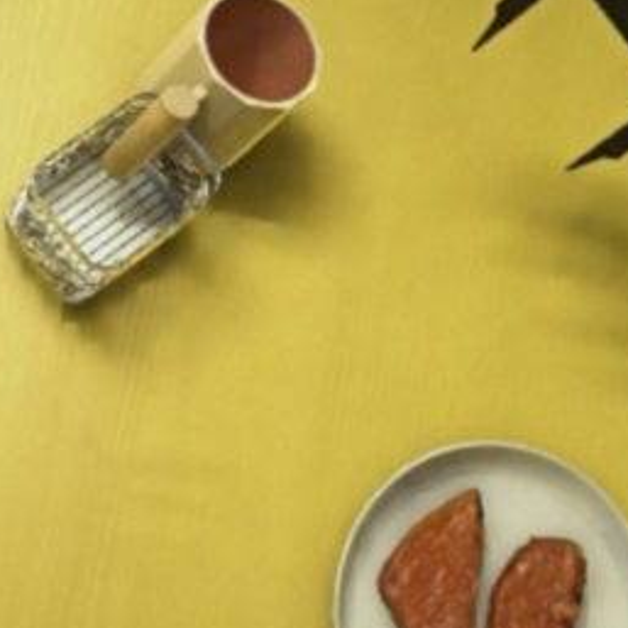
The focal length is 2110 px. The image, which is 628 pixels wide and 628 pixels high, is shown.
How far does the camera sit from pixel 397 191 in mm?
1392

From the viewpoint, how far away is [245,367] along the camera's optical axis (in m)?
1.333

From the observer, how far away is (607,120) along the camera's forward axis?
1.452m

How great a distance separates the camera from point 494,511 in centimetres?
136.0

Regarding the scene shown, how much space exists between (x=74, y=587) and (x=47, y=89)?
1.027 ft

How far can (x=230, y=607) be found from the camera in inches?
51.10

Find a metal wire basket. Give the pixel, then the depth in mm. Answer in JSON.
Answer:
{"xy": [81, 228], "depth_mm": 1310}

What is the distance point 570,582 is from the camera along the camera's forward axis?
1346mm

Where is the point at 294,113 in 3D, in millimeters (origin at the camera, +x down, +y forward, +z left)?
(-132, 1381, 13)

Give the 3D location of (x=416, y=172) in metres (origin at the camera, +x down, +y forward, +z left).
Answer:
(-0.094, 1.399, -0.068)

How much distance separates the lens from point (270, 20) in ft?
4.222

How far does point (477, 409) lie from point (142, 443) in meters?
0.225

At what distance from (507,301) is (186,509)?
261 millimetres

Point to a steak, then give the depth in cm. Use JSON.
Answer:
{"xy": [414, 597], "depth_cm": 131.6}

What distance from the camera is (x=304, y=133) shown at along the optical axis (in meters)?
1.380
